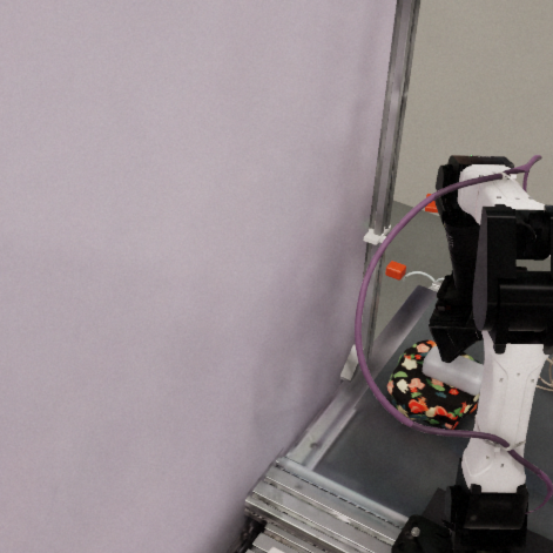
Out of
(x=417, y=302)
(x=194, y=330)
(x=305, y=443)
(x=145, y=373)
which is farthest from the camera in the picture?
(x=417, y=302)

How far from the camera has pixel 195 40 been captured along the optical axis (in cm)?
77.9

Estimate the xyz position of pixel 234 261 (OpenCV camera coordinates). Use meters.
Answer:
(-0.043, -0.016, 0.988)

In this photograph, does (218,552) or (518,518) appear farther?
(218,552)

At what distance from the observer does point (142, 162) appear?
0.775 meters

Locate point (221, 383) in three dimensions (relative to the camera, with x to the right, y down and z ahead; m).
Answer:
(-0.061, 0.118, 1.070)

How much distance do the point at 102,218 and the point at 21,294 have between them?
0.093 meters

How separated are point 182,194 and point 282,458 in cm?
58.0

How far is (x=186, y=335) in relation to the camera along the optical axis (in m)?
0.952

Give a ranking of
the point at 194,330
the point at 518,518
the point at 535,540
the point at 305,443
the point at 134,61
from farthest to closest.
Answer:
the point at 305,443 > the point at 535,540 > the point at 518,518 > the point at 194,330 > the point at 134,61

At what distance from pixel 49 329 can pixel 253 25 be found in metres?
0.320

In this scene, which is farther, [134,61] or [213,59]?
[213,59]

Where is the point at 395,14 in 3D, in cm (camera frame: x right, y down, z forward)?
(13.8, -30.6, 113.1)

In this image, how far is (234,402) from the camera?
3.681 feet

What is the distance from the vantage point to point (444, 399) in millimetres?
1351

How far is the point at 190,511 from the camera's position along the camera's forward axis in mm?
1125

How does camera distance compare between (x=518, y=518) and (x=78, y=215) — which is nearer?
(x=78, y=215)

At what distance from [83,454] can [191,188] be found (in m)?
0.255

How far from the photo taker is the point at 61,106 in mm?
663

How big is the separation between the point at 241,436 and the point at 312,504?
17.2 cm

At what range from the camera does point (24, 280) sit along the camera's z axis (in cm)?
69.6

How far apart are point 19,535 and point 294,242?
455 millimetres

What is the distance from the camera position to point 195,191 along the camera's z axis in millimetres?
867
